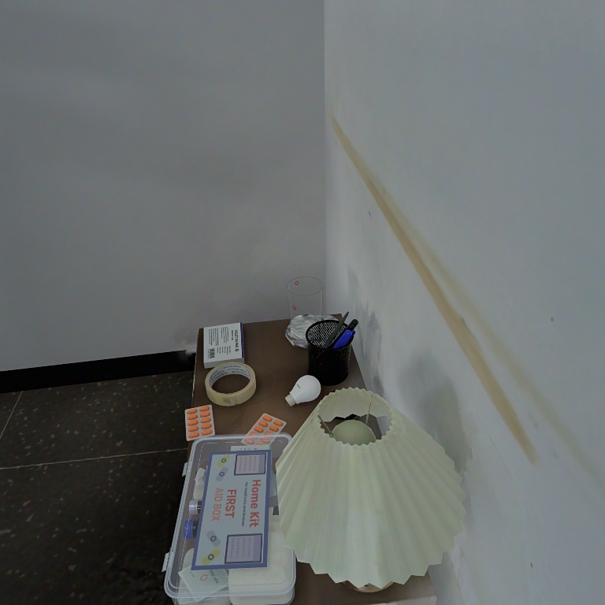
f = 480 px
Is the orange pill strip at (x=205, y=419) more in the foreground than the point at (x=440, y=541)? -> no
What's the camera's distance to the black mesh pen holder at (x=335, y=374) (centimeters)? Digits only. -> 87.7
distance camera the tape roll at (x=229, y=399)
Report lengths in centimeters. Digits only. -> 84.6
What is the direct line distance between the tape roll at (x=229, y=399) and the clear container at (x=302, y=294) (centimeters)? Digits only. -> 27.7
